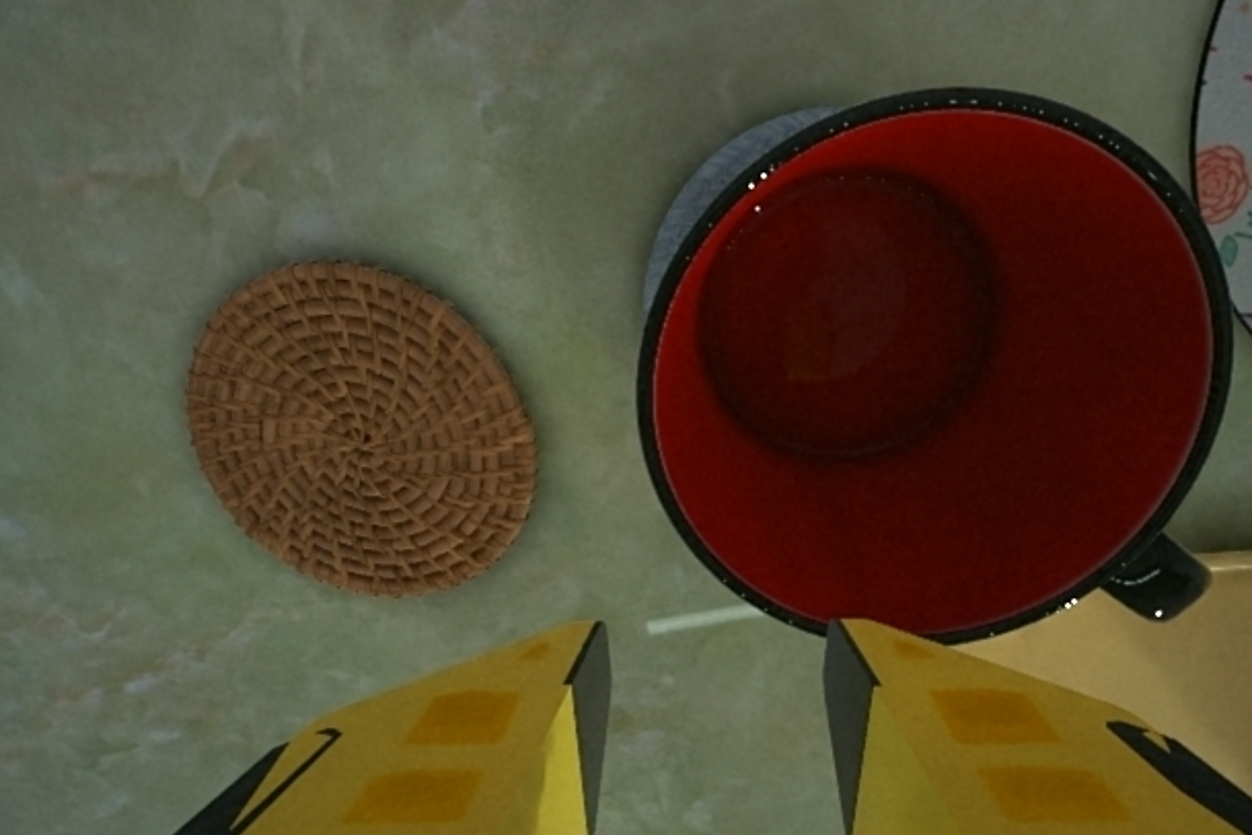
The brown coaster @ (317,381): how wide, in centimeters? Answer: 10.7
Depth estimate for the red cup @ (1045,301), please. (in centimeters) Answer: 14.2
